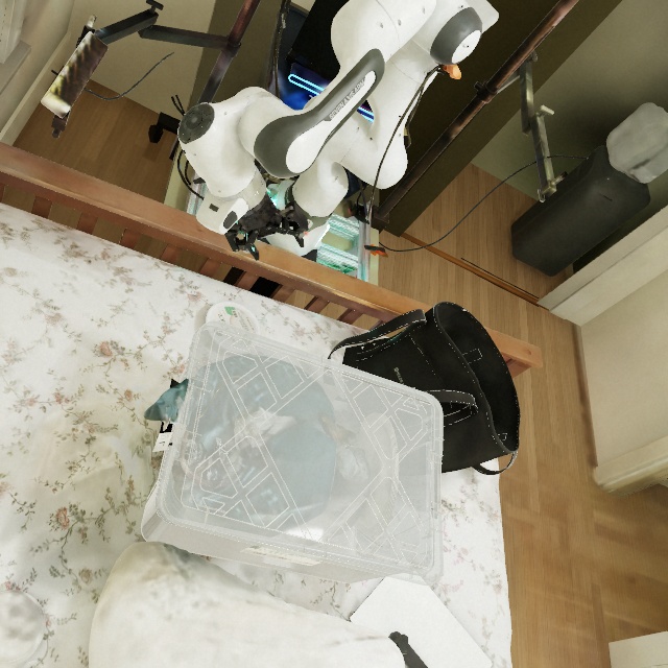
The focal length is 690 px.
Depth comparison between the teal cloth at <162, 412> and the spot at pixel <103, 129>: which is farther?
spot at pixel <103, 129>
Checking: how far is the storage box lid at <326, 434> from my camera right now in feet?
4.2
At what distance from the camera does the black bag at <478, 414> appear in feet?
4.9
From the camera, how far is the spot at pixel <238, 78> in feet?
6.6
In this picture, how far from the camera is the spot at pixel <210, 293> in feet?
5.4
Straight-line distance, the storage box lid at <326, 434> to the black bag at <478, 414> in feet?
1.3
How far is the teal cloth at <162, 412> away from the spot at pixel <104, 134> in feet?
6.6
